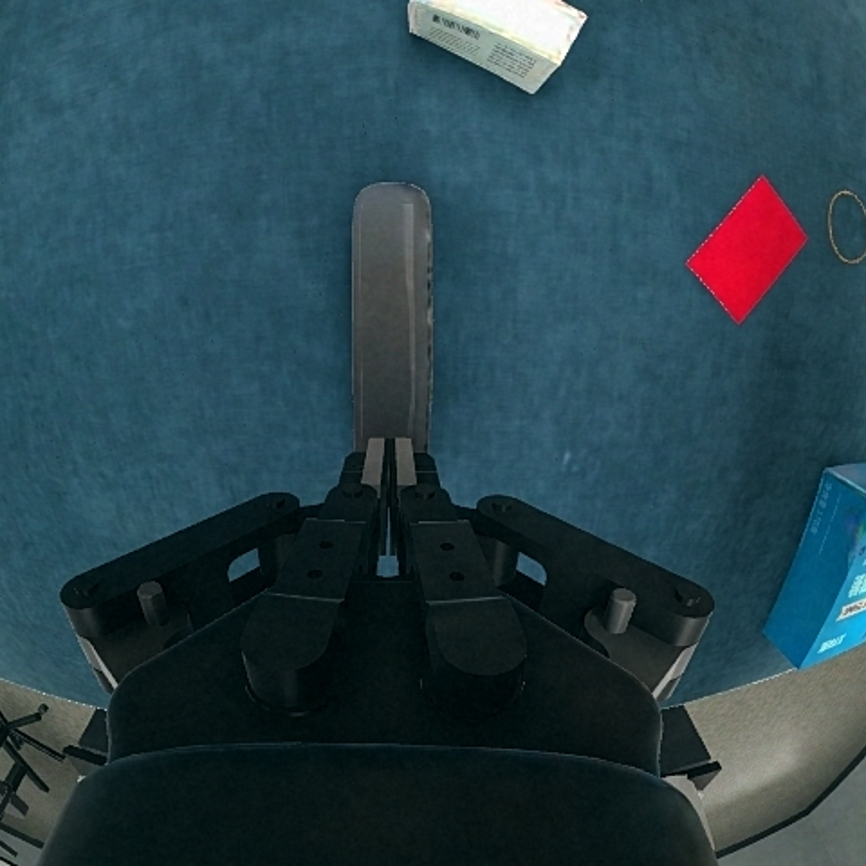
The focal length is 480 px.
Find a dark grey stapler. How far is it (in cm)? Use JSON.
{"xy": [394, 302], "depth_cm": 15.5}
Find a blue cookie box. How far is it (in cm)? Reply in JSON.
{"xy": [852, 594], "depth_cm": 19.9}
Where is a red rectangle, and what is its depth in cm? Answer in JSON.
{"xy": [756, 219], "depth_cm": 17.2}
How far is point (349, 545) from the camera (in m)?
0.085
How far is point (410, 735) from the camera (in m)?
0.053
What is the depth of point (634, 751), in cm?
4.7
